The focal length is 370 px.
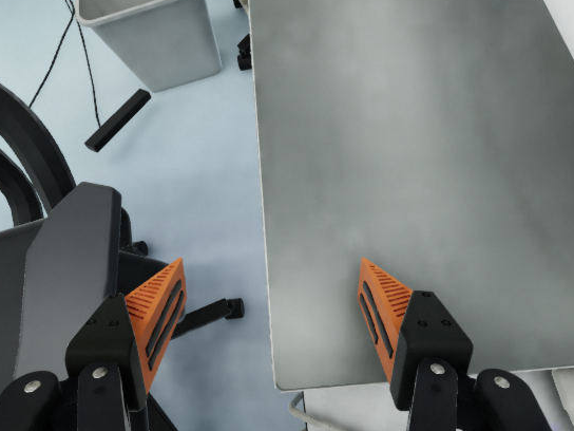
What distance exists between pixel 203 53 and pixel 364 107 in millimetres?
1172

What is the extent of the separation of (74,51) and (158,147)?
684mm

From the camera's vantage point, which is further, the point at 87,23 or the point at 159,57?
the point at 159,57

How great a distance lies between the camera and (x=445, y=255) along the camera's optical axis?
0.680 ft

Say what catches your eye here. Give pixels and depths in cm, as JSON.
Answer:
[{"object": "waste bin", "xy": [139, 6], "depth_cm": 103.6}]

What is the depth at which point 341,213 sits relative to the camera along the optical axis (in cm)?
21.8

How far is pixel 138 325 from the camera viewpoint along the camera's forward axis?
0.453 feet

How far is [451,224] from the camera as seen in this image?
0.214 meters

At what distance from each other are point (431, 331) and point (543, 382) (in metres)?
0.131

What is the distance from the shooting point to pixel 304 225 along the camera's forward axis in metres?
0.216

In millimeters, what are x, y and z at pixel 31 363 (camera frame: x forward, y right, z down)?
(326, -233, 135)

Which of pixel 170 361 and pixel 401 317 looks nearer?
pixel 401 317

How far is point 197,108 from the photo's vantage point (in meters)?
1.327

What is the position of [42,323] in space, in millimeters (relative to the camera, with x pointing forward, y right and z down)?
(339, -230, 102)

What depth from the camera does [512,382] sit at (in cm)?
11.6

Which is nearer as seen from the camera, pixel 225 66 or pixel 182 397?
pixel 182 397

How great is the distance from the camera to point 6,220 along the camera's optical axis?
1.258 meters

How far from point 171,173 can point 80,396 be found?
3.908 feet
